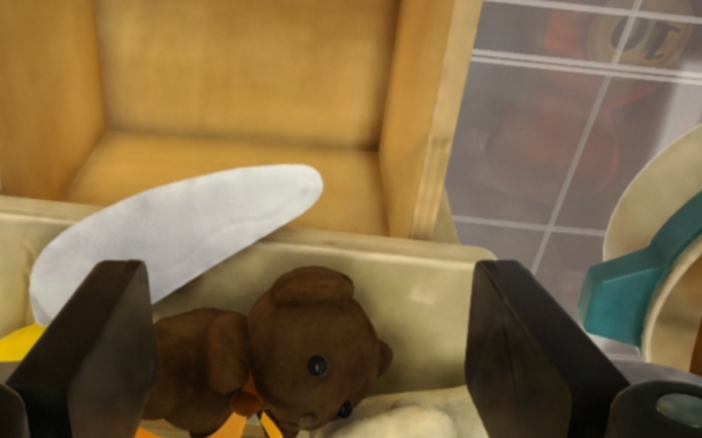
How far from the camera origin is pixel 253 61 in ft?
0.744

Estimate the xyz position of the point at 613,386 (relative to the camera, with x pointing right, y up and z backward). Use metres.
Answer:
(0.026, -0.017, -0.067)

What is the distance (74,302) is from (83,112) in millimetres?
147

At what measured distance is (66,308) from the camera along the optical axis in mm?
79

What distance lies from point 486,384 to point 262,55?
16.2 centimetres

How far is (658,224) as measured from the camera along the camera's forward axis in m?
0.242

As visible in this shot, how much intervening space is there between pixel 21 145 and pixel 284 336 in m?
0.089

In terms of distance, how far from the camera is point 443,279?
0.159 metres

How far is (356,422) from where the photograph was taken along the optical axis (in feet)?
0.461

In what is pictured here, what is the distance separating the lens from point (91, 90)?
0.712ft

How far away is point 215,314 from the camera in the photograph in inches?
5.91

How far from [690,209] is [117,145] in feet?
0.649

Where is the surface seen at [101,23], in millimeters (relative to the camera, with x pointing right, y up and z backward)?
(-84, 66, -218)

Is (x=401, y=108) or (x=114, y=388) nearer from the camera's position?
(x=114, y=388)

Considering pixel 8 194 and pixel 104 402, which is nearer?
pixel 104 402

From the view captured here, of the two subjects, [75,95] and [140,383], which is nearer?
[140,383]

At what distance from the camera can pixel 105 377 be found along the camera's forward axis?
75mm
